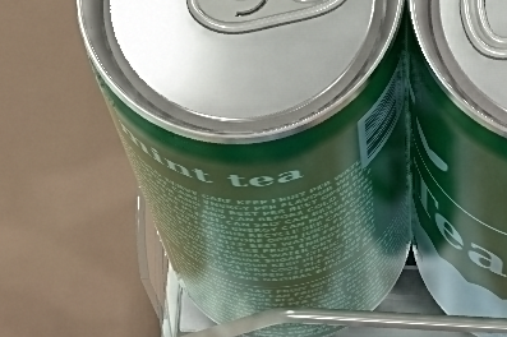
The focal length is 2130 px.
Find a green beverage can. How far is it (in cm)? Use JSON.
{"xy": [240, 164], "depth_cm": 33.6}
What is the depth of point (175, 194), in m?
0.362
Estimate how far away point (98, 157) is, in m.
0.479
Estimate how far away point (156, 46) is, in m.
0.337
